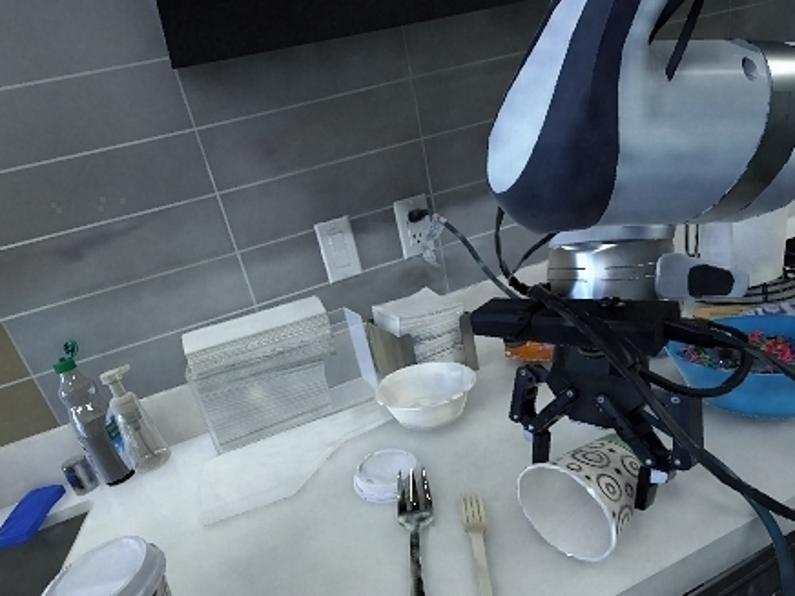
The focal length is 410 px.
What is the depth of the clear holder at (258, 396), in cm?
69.2
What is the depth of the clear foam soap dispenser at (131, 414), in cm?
69.4
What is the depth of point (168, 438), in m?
0.78
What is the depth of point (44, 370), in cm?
70.6
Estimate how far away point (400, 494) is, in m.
0.47
